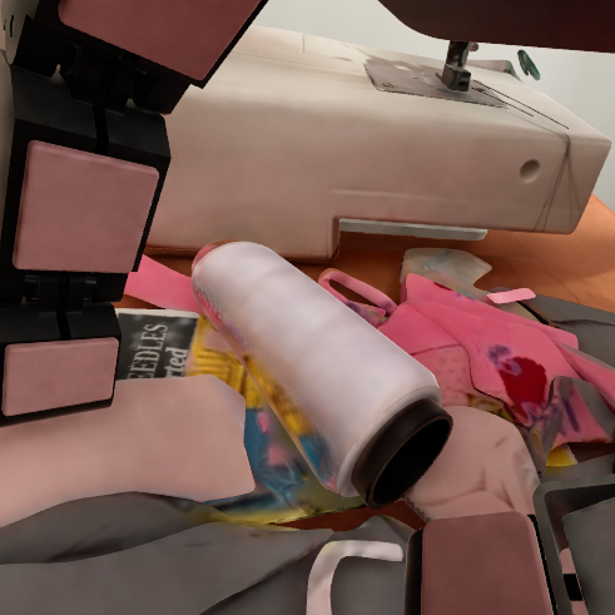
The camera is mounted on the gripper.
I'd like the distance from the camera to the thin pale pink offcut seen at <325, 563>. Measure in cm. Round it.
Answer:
10 cm
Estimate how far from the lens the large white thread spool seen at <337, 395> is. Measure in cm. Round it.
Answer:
11 cm
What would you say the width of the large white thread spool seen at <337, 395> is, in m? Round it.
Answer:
0.04 m
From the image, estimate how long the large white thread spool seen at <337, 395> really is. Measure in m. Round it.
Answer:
0.11 m
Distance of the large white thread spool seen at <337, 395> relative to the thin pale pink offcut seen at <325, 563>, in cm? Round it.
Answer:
4 cm
